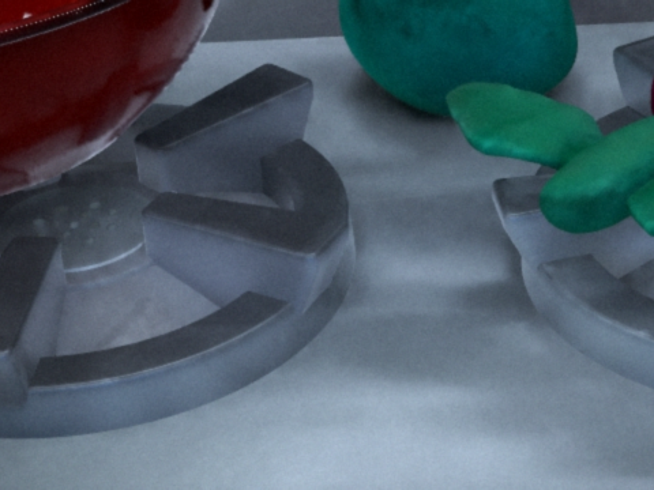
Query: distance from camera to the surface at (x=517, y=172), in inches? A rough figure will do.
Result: 23 inches
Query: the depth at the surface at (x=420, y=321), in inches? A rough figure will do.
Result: 21 inches
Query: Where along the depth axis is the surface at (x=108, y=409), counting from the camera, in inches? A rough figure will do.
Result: 19 inches
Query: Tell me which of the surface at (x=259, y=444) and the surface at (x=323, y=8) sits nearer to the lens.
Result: the surface at (x=259, y=444)
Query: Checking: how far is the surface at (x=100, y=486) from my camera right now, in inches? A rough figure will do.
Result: 19 inches
